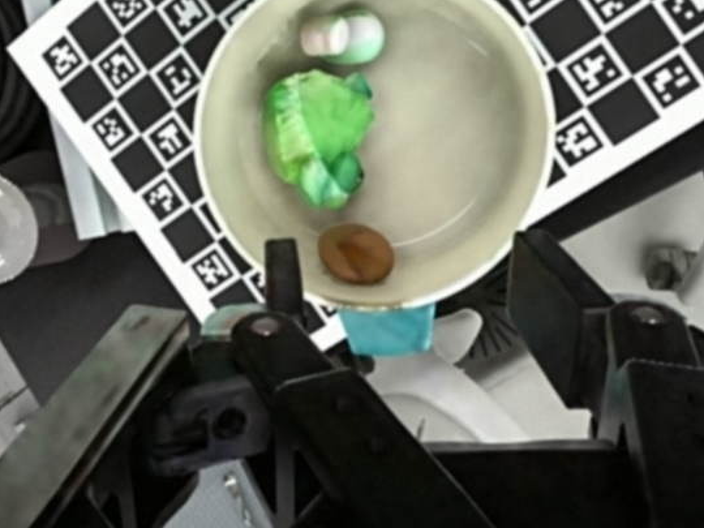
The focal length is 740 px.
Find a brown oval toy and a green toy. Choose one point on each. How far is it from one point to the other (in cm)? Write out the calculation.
Brown oval toy: at (369, 261), depth ~ 29.1 cm
Green toy: at (323, 138), depth ~ 29.0 cm
Difference across the image ~ 5.1 cm
Depth difference = 29.1 - 29.0 = 0.1 cm
Distance = sqrt(difference across the image**2 + depth difference**2) = sqrt(5.1**2 + 0.1**2) = 5.1 cm
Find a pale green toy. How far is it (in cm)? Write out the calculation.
Location: (352, 47)
Opposite edges: (301, 37), (384, 37)
Size in the image = 384 - 301 = 83 px
Actual size ~ 3.4 cm
Distance from the camera = focal length * actual size / size in the image = 740 * 3.4 / 83 = 30.3 cm
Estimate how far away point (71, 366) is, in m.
0.441
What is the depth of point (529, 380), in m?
1.155
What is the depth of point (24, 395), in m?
1.037
